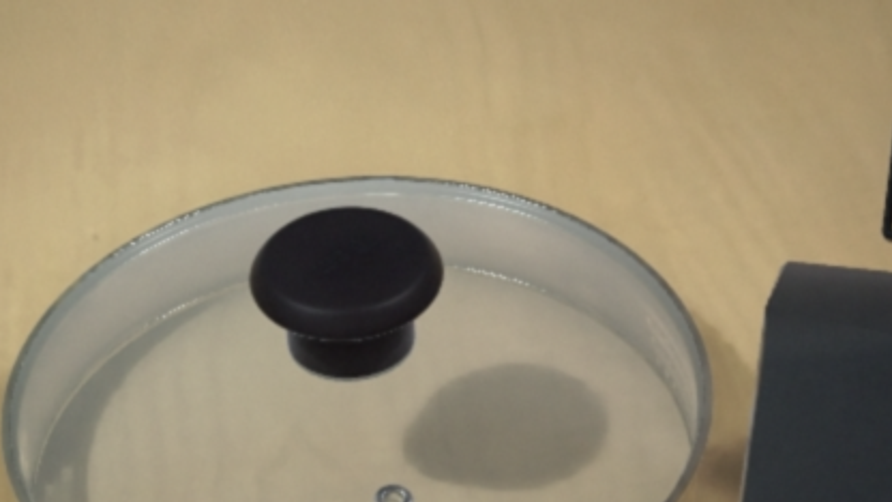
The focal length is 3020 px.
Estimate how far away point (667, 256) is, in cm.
96.7
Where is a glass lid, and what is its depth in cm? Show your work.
Position in the image: (151, 406)
Edge pixels: (2, 447), (704, 447)
Size in the image = 704 - 2 = 702 px
True size ≈ 20.0 cm
Depth = focal length * true size / size in the image = 3020 * 20.0 / 702 = 86.0 cm
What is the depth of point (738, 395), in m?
0.915
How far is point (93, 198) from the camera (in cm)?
100.8
